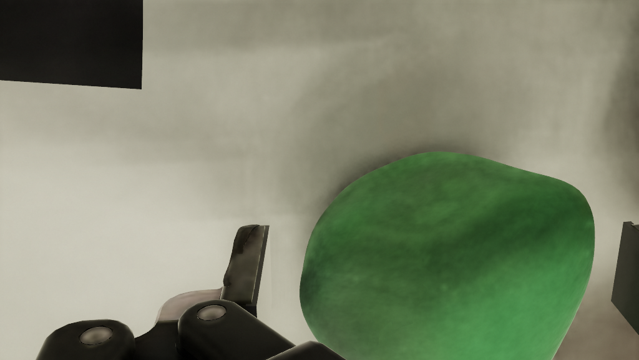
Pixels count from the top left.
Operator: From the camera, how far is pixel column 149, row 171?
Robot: Somewhere near 16.8 centimeters.
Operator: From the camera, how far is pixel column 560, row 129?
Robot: Somewhere near 18.7 centimeters.
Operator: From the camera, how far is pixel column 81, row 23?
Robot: Somewhere near 15.0 centimeters.
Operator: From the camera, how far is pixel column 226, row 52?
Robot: Somewhere near 15.9 centimeters.
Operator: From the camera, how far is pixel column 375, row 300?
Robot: Somewhere near 13.9 centimeters.
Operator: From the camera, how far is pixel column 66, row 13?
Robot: Somewhere near 14.9 centimeters.
